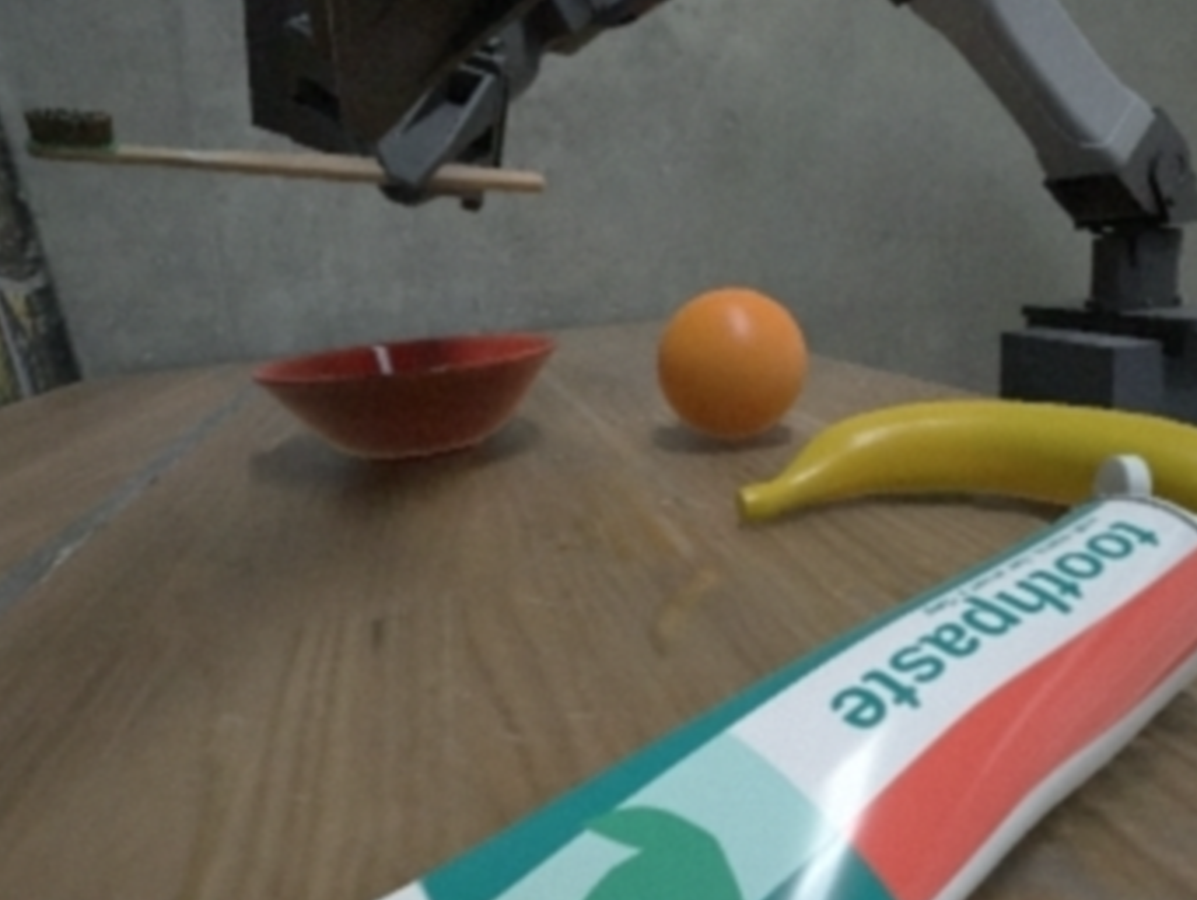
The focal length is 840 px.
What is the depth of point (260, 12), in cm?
41.9
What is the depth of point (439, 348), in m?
0.543
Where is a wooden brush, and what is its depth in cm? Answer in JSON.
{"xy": [85, 141], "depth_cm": 30.2}
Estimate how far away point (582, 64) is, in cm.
107.2
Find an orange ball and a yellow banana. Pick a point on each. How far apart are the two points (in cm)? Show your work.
Orange ball: pixel (715, 379), depth ~ 40.0 cm
Yellow banana: pixel (1037, 450), depth ~ 28.3 cm
Offset across the image ~ 9.6 cm
Depth offset = 40.0 - 28.3 = 11.7 cm
Straight-line distance = sqrt(offset across the image**2 + depth offset**2) = sqrt(9.6**2 + 11.7**2) = 15.1 cm
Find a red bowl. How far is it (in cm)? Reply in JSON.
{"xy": [372, 393], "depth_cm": 39.7}
